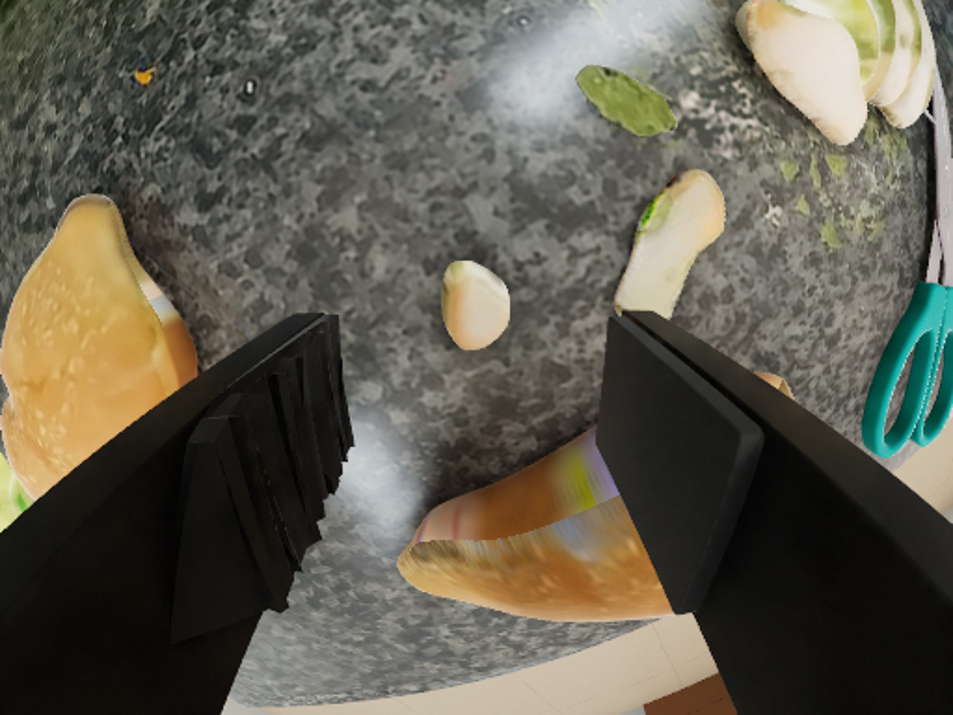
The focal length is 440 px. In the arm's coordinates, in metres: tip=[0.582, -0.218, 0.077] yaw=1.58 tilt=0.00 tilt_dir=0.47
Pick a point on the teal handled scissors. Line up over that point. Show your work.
Teal handled scissors: at (935, 332)
Spot straight below the gripper: (472, 317)
Offset right in the picture ≈ 0.228 m
Offset up in the picture ≈ 0.000 m
Picture right, in the arm's axes = (cos(yaw), sin(yaw)) = (cos(1.58), sin(1.58)) = (-0.009, 1.000)
Picture up, in the arm's axes = (-sin(yaw), cos(yaw)) = (-1.000, -0.009)
Move = offset right · picture right + offset up · picture up = 0.228 · (-0.009, 1.000) + 0.000 · (-1.000, -0.009) = (-0.002, 0.228) m
Goal = tip + move = (0.582, -0.218) + (-0.002, 0.228) = (0.580, 0.010) m
Length of the move = √((-0.002)² + 0.228²) = 0.228 m
Already lined up (within 0.02 m)? 0.228 ≥ 0.02, so no
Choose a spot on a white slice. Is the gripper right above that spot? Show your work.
White slice: at (784, 34)
Spot straight below the gripper: (472, 317)
Offset right in the picture ≈ 0.105 m
Offset up in the picture ≈ 0.103 m
Picture right, in the arm's axes = (cos(yaw), sin(yaw)) = (cos(1.58), sin(1.58)) = (-0.009, 1.000)
Picture up, in the arm's axes = (-sin(yaw), cos(yaw)) = (-1.000, -0.009)
Move = offset right · picture right + offset up · picture up = 0.105 · (-0.009, 1.000) + 0.103 · (-1.000, -0.009) = (-0.104, 0.104) m
Goal = tip + move = (0.582, -0.218) + (-0.104, 0.104) = (0.478, -0.114) m
Length of the move = √((-0.104)² + 0.104²) = 0.147 m
Lined up (within 0.02 m)? 0.147 ≥ 0.02, so no
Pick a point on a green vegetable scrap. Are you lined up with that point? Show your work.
Green vegetable scrap: at (620, 92)
Spot straight below the gripper: (472, 317)
Offset right in the picture ≈ 0.047 m
Offset up in the picture ≈ 0.073 m
Picture right, in the arm's axes = (cos(yaw), sin(yaw)) = (cos(1.58), sin(1.58)) = (-0.009, 1.000)
Picture up, in the arm's axes = (-sin(yaw), cos(yaw)) = (-1.000, -0.009)
Move = offset right · picture right + offset up · picture up = 0.047 · (-0.009, 1.000) + 0.073 · (-1.000, -0.009) = (-0.073, 0.046) m
Goal = tip + move = (0.582, -0.218) + (-0.073, 0.046) = (0.509, -0.172) m
Length of the move = √((-0.073)² + 0.046²) = 0.086 m
Lined up (within 0.02 m)? 0.086 ≥ 0.02, so no
